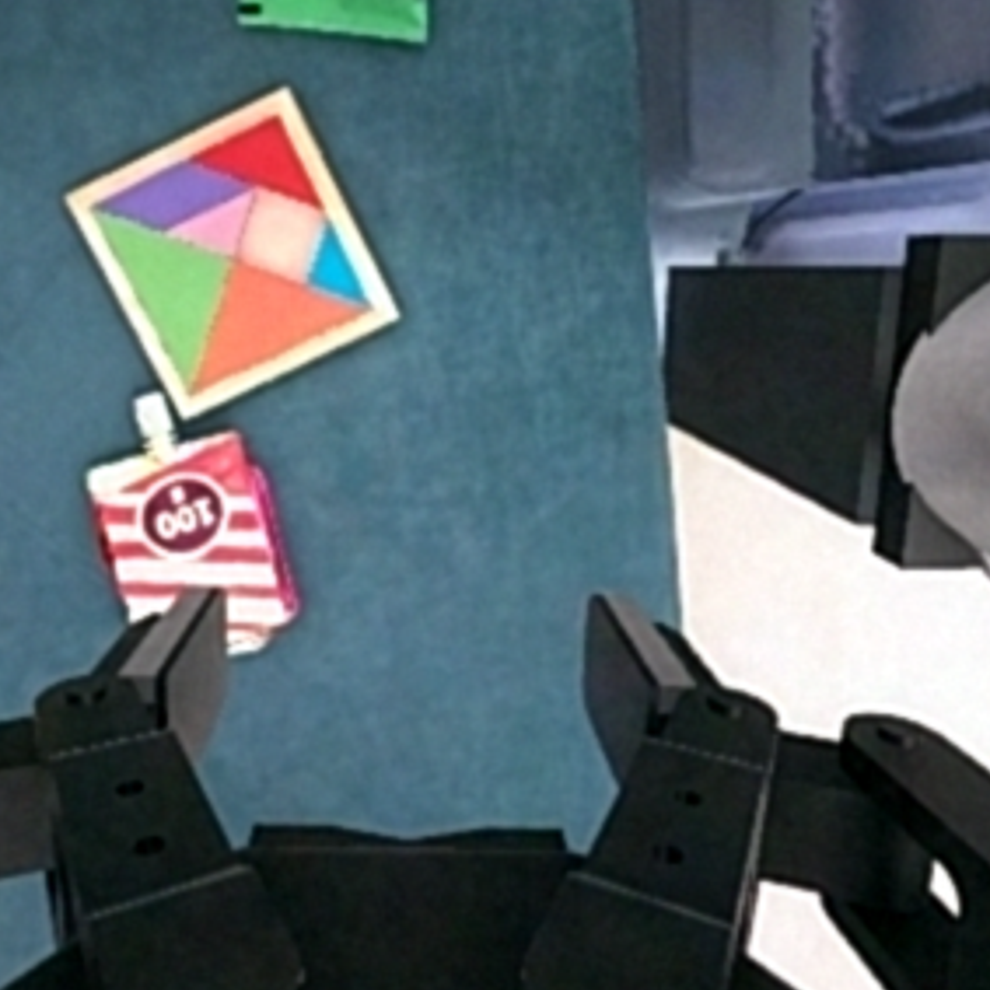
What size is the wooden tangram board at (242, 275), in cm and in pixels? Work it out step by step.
Actual size ≈ 11.9 cm
Endpoints: (175, 140), (290, 370)
Size in pixels = √((290 - 175)² + (370 - 140)²) = 257 px
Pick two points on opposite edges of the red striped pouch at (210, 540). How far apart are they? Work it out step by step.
Actual size ≈ 8.1 cm
Endpoints: (108, 568), (272, 524)
Size in pixels = √((272 - 108)² + (568 - 524)²) = 170 px
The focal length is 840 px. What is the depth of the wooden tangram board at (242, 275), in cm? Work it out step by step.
Depth = focal length · actual size / size in pixels = 840 · 11.9 / 257 = 38.9 cm
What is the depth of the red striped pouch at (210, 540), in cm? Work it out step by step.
Depth = focal length · actual size / size in pixels = 840 · 8.1 / 170 = 40.0 cm
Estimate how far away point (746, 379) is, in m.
0.598
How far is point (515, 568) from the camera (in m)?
0.455
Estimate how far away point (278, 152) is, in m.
0.398
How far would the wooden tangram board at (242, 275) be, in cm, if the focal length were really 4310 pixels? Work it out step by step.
Depth = focal length · actual size / size in pixels = 4310 · 11.9 / 257 = 199.6 cm
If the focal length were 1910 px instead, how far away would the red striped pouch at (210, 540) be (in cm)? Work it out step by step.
Depth = focal length · actual size / size in pixels = 1910 · 8.1 / 170 = 91.0 cm
